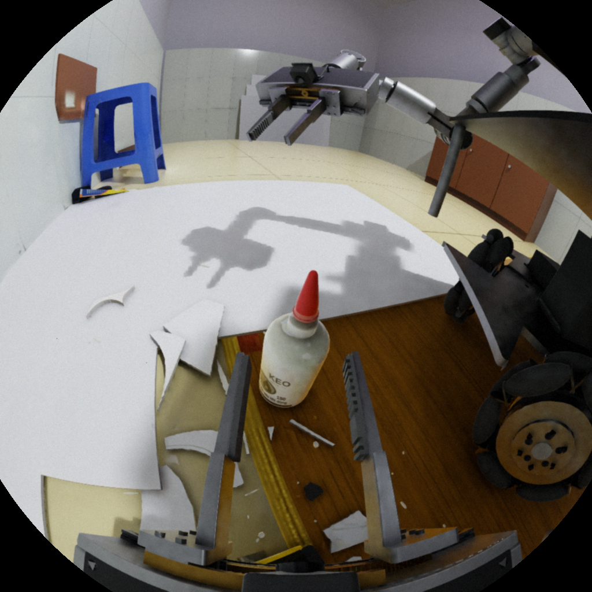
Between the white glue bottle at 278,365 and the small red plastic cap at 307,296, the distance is 6 cm.
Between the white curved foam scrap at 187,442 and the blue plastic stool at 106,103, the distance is 144 cm.
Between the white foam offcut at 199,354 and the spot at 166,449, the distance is 11 cm.
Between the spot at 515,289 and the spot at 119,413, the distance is 47 cm.
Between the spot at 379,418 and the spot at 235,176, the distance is 103 cm.
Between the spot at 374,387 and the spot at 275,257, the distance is 28 cm.
